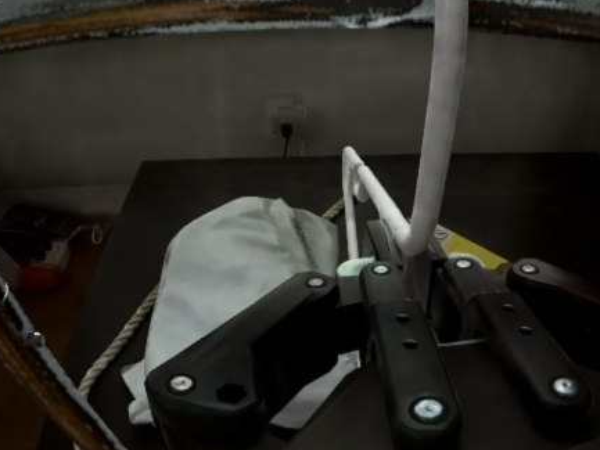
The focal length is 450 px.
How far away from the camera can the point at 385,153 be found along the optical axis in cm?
124.5

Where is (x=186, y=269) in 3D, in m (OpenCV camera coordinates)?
(-0.131, 0.053, 0.514)

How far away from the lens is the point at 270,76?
3.534 feet

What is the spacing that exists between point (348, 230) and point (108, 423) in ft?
1.040

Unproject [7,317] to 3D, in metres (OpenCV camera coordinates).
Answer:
(-0.129, 0.045, 0.172)

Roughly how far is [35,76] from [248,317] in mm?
1214

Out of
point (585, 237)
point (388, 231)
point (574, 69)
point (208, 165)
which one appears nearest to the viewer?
point (388, 231)

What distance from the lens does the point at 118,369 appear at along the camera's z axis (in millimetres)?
464

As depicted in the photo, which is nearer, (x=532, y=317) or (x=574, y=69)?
(x=532, y=317)

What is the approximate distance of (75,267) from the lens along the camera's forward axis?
47.30 inches

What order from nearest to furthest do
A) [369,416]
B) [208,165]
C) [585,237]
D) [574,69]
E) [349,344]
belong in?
[369,416] < [349,344] < [585,237] < [208,165] < [574,69]

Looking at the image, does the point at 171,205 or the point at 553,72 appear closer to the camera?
the point at 171,205

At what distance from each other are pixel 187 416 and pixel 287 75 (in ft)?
3.539

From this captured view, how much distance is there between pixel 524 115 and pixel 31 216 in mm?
1521

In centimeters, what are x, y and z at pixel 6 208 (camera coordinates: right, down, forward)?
(-95.2, -2.9, 126.5)

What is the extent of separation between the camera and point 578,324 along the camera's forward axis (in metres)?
0.103

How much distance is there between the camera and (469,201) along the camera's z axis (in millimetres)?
677

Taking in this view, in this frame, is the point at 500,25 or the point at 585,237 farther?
the point at 585,237

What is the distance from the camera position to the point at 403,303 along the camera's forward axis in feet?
0.324

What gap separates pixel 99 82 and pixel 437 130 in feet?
3.772

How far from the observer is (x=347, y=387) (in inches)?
3.45

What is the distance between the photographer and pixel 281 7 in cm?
8.8

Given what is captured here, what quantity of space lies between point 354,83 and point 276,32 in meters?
0.239
